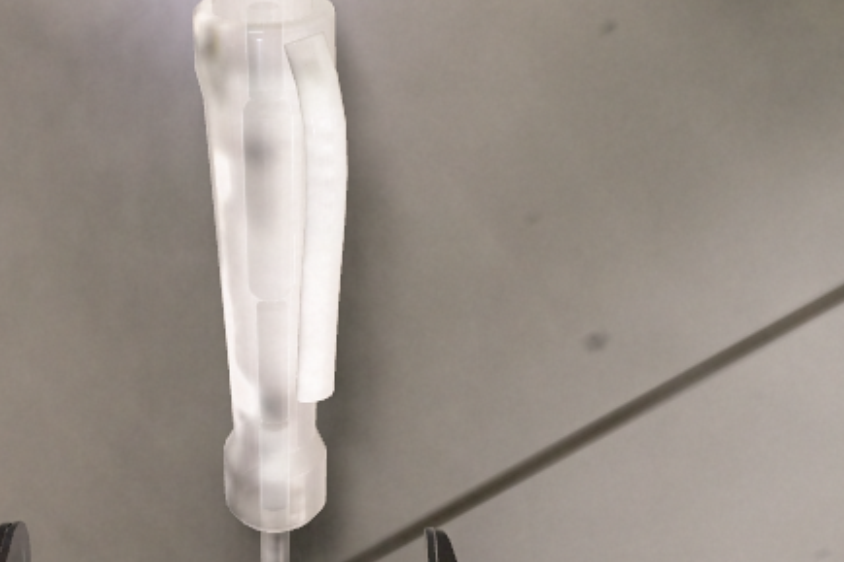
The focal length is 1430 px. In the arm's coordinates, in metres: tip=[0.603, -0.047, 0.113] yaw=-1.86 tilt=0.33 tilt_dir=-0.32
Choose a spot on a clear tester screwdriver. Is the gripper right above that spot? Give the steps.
Clear tester screwdriver: pixel (281, 475)
Where the gripper would land: (248, 302)
Error right in the picture ~ 0.004 m
Error up in the picture ~ -0.024 m
Picture right, in the arm's axes = (cos(yaw), sin(yaw)) = (cos(-1.86), sin(-1.86)) = (-0.285, -0.958)
Picture up, in the arm's axes = (-sin(yaw), cos(yaw)) = (0.958, -0.285)
Move = error right * picture right + error up * picture up = 0.004 * (-0.285, -0.958) + (-0.024) * (0.958, -0.285) = (-0.024, 0.003) m
New position = tip + move = (0.603, -0.047) + (-0.024, 0.003) = (0.579, -0.044) m
Distance to move = sqrt((-0.024)**2 + 0.003**2) = 0.024 m
Lined up (within 0.02 m)? 0.024 >= 0.02, so no
